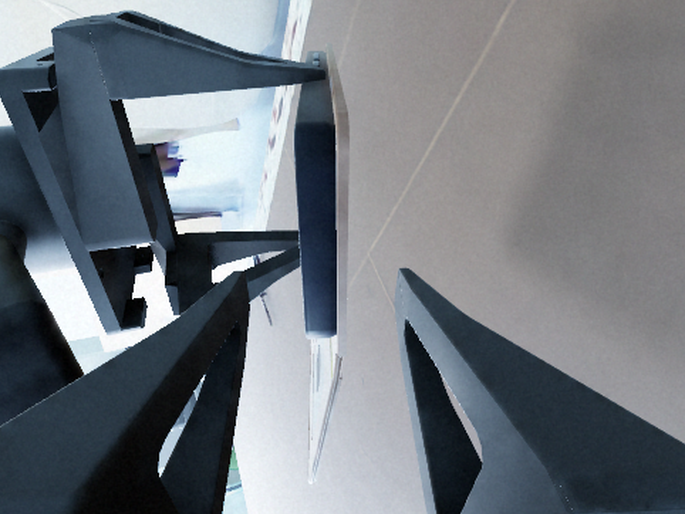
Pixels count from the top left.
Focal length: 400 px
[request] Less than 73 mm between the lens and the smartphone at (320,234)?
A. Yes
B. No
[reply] B
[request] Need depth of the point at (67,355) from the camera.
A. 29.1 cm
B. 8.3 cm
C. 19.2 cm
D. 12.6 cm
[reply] B
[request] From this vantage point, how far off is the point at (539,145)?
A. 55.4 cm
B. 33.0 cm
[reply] B
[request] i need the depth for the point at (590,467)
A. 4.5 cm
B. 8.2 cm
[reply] A
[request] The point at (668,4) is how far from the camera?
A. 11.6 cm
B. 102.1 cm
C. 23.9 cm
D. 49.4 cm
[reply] C
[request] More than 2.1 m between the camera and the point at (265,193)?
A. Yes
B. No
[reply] B
